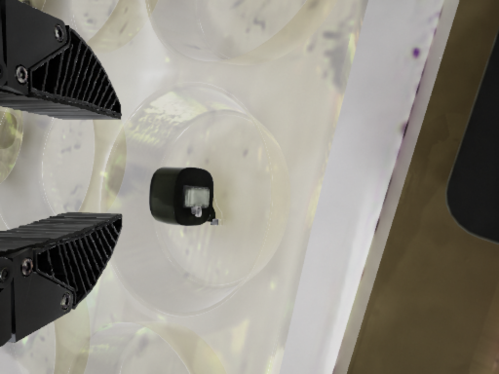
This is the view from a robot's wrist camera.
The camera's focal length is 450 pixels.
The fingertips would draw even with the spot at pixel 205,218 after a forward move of 42 mm.
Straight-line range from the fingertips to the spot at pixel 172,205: 40 mm.
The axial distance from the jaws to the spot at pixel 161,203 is 26 mm.
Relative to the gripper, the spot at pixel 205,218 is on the right.
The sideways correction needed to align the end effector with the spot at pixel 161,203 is 20 mm right.
